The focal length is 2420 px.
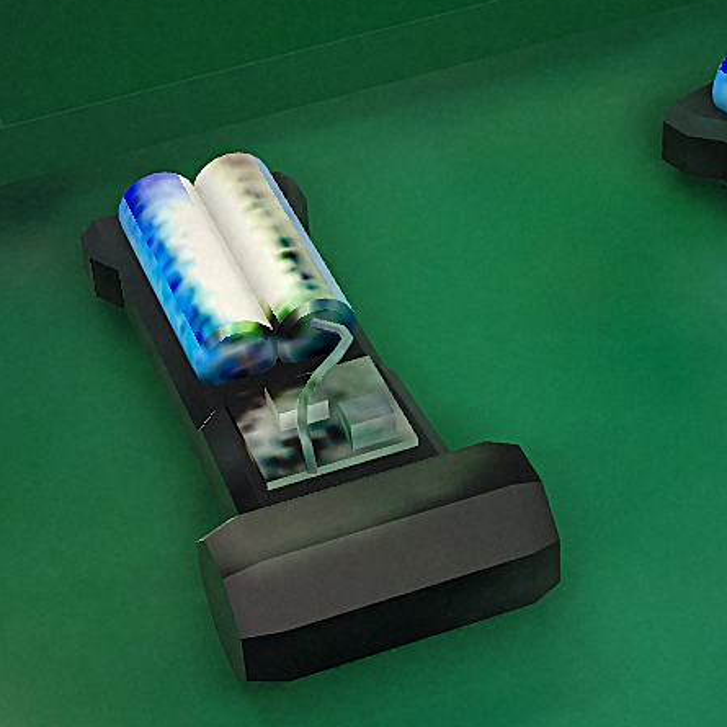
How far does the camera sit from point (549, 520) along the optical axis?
496mm

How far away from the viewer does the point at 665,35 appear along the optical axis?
682 millimetres

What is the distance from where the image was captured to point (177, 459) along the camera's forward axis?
55.9 cm

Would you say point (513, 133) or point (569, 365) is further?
point (513, 133)

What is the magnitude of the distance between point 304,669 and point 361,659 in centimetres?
2.2

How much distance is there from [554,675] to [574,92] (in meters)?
0.215

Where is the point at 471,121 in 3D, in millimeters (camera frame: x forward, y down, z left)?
(655, -65, -29)

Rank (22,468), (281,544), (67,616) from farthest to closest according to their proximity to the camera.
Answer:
(22,468) > (67,616) > (281,544)

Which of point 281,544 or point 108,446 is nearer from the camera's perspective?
point 281,544

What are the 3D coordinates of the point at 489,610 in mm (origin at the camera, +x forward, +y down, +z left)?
(497, 51, -26)

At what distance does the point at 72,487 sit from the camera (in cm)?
55.4

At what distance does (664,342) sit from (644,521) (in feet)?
0.204

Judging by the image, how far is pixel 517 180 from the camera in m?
0.633

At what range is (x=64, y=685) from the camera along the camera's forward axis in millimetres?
507

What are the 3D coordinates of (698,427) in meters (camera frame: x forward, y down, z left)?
(0.556, 0.015, -0.077)

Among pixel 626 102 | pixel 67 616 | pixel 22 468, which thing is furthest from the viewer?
pixel 626 102

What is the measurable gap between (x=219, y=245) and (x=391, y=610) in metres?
0.115

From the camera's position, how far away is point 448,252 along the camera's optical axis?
61.2 centimetres

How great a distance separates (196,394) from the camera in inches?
21.39

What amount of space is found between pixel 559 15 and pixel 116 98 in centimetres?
12.9

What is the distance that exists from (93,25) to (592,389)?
0.193 metres

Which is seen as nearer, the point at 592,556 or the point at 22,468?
the point at 592,556

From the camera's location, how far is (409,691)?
499 millimetres
